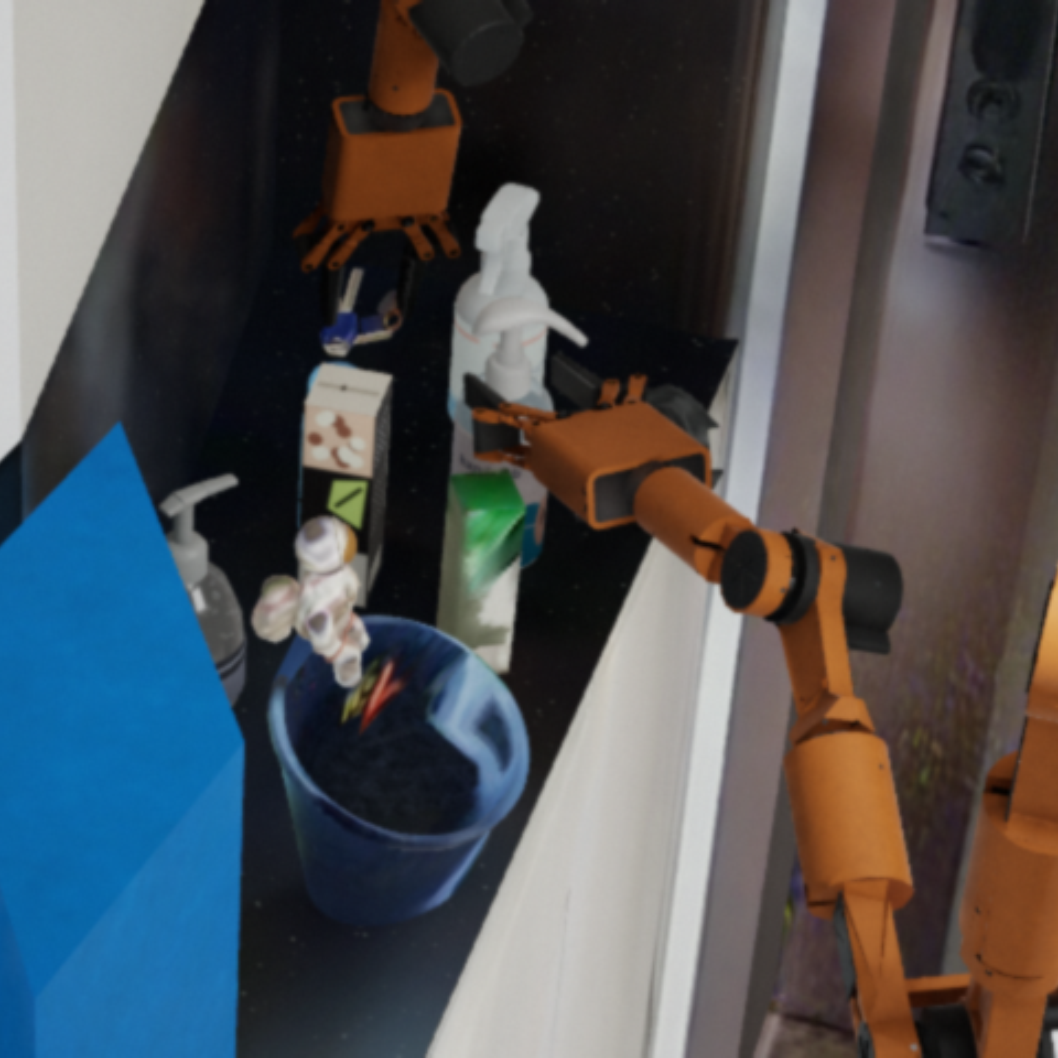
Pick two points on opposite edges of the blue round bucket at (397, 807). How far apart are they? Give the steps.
Physical size ≈ 17.9 cm
Opposite edges: (370, 615), (439, 903)
Size in the image = √((439 - 370)² + (903 - 615)²) = 296 px
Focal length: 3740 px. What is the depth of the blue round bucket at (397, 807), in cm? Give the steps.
Distance from the camera = focal length × physical size / size in the image = 3740 × 17.9 / 296 = 226.2 cm
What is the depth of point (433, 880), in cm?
223.4
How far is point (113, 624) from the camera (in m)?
1.895
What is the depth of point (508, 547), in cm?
236.7
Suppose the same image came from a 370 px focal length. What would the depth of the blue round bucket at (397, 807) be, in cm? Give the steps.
Distance from the camera = focal length × physical size / size in the image = 370 × 17.9 / 296 = 22.4 cm
